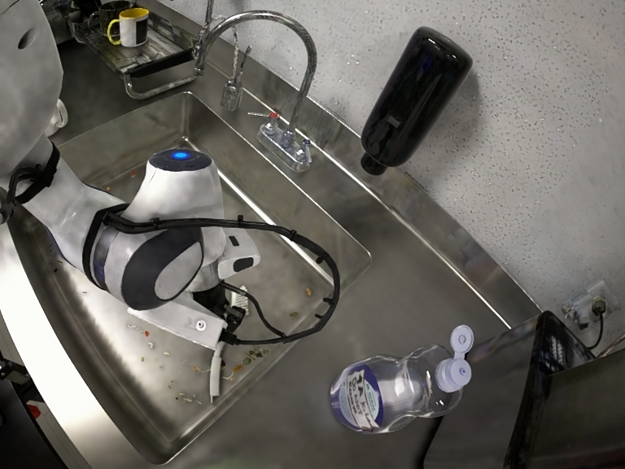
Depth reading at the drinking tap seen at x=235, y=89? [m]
0.685m
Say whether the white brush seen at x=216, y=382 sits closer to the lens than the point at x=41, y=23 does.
no
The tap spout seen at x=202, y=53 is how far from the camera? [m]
0.460m
